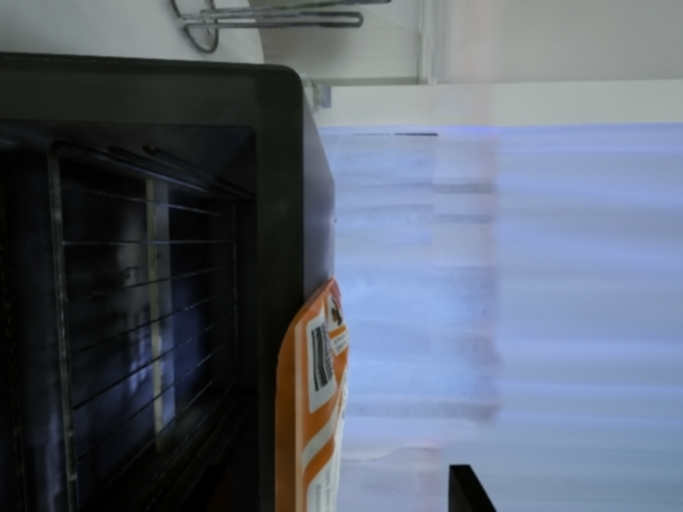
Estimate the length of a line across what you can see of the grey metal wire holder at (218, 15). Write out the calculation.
Real size: about 22.7 cm
Opposite edges: (182, 27), (360, 27)
Size in the image = 360 - 182 = 178 px
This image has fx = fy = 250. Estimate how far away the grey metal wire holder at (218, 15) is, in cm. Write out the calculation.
Distance = focal length * real size / size in the image = 250 * 22.7 / 178 = 31.9 cm
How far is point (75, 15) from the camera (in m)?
0.206
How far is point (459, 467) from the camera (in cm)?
8.3
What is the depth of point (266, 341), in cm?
12.2
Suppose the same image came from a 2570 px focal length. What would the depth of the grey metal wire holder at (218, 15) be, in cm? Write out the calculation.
Distance = focal length * real size / size in the image = 2570 * 22.7 / 178 = 327.7 cm
